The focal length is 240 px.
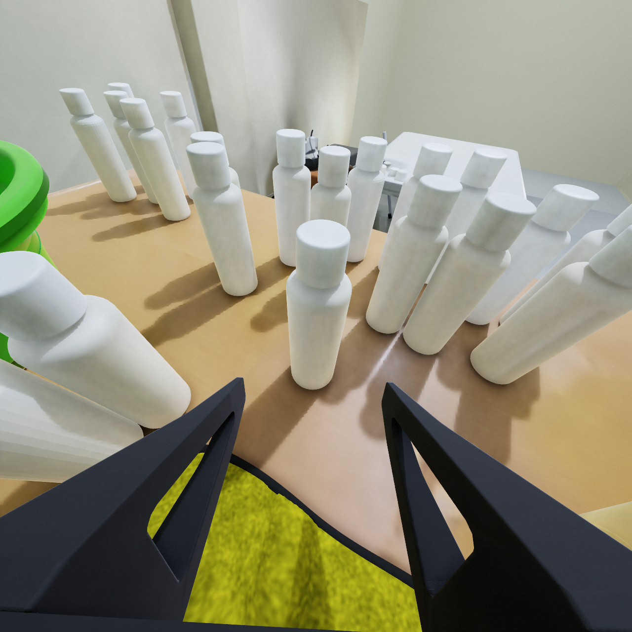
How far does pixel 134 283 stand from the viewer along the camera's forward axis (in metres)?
0.26

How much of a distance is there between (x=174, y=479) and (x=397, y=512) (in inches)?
5.71

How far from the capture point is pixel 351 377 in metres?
0.20

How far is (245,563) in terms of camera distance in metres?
0.12

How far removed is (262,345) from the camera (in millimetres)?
220

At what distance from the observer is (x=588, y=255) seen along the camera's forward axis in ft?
0.56

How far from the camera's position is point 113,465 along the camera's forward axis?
0.175 ft

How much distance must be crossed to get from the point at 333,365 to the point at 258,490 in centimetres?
9.0

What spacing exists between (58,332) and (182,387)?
9.1 cm

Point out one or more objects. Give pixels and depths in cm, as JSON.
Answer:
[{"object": "white plastic bottle", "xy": [312, 314], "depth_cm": 12.1}]

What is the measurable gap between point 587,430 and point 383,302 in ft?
0.60

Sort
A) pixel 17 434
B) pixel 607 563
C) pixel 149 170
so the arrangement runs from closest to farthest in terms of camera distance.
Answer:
1. pixel 607 563
2. pixel 17 434
3. pixel 149 170

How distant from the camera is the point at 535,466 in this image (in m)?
0.17

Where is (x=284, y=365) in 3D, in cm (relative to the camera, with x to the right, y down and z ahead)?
(-2.8, 4.3, 20.7)

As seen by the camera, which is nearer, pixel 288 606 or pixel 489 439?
pixel 288 606

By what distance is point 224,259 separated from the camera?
219 millimetres

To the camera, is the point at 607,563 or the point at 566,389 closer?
the point at 607,563

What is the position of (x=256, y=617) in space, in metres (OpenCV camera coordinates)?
(-0.026, 0.132, 0.103)
